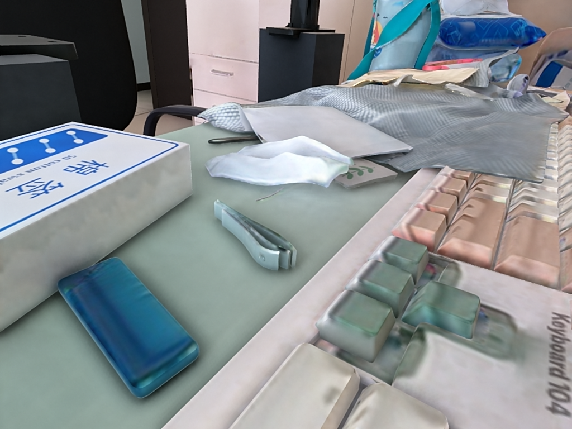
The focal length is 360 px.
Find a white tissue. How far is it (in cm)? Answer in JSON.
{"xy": [324, 165], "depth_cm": 19.3}
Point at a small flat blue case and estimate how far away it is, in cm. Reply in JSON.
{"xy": [141, 317], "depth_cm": 11.0}
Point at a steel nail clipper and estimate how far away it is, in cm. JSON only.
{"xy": [259, 239], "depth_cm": 14.7}
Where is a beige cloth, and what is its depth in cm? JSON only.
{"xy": [460, 77], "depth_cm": 43.5}
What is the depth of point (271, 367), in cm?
8.5
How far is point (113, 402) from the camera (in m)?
0.09
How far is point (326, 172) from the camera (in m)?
0.19
